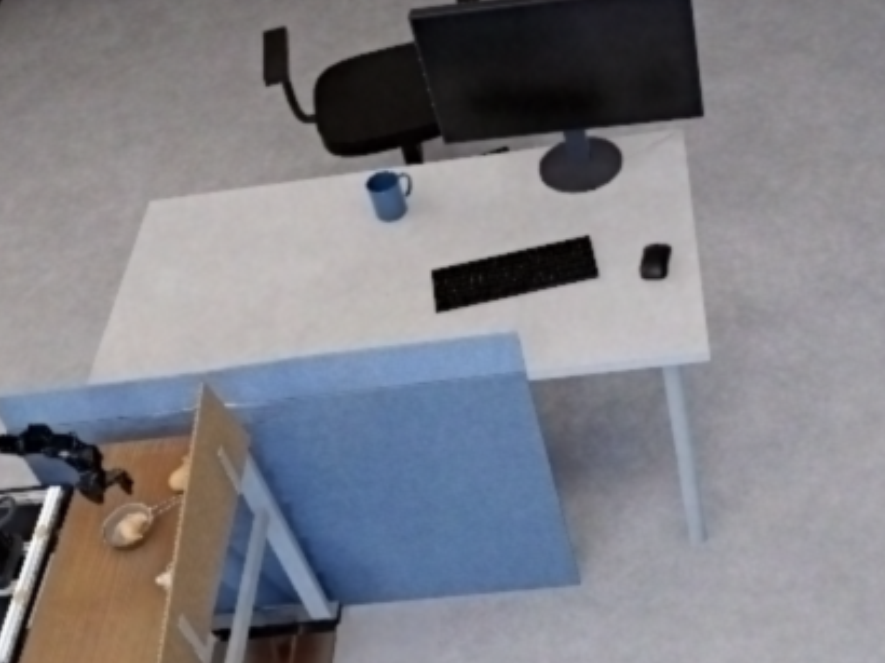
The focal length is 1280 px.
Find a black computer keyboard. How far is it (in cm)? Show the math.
Location: (564, 262)
Edge pixels: (434, 291), (593, 256)
Size in the image = √((593 - 434)² + (291 - 256)²) = 163 px
Physical size ≈ 35.3 cm
Distance from the camera = focal length × physical size / size in the image = 1280 × 35.3 / 163 = 277.2 cm
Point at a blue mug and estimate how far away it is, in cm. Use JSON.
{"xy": [383, 199], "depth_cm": 296.1}
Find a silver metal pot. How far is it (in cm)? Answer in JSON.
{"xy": [115, 521], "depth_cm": 251.8}
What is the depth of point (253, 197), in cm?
318.0
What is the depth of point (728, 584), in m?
2.998
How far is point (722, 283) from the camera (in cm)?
369.9
